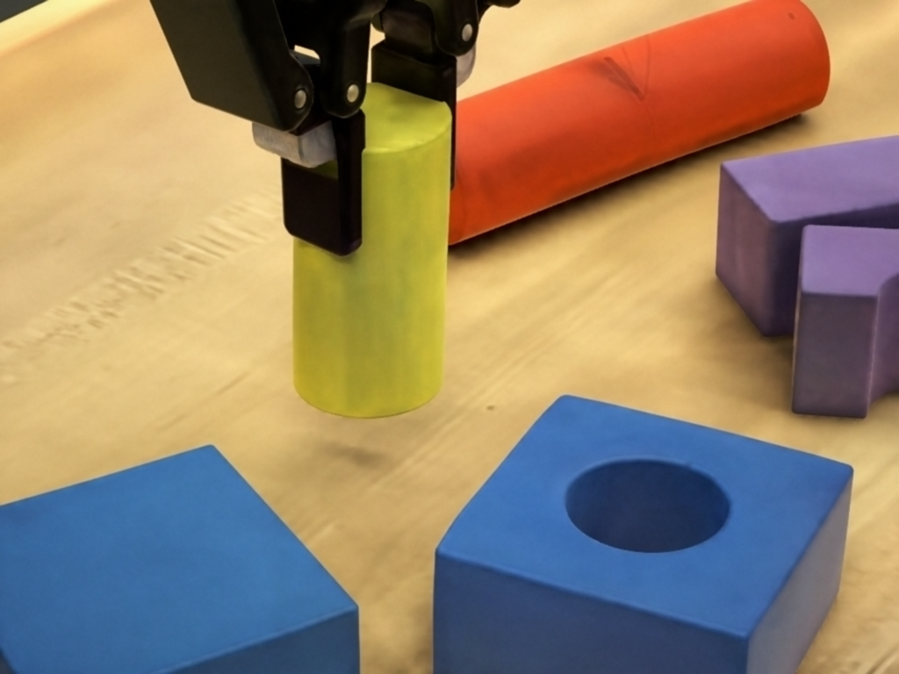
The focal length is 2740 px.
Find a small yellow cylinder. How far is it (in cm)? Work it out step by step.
Pixel: (350, 370)
Edges: (364, 418), (376, 82)
Size in the image = √((376 - 364)² + (418 - 82)²) = 336 px
Actual size ≈ 8.3 cm
Depth = focal length × actual size / size in the image = 2740 × 8.3 / 336 = 67.7 cm
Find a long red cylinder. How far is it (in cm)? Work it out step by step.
Pixel: (702, 71)
Edges: (602, 49), (646, 168)
Size in the image = √((646 - 602)² + (168 - 49)²) = 127 px
Actual size ≈ 3.9 cm
Depth = focal length × actual size / size in the image = 2740 × 3.9 / 127 = 84.1 cm
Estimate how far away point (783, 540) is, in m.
0.62
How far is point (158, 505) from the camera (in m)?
0.63
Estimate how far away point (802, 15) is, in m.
0.87
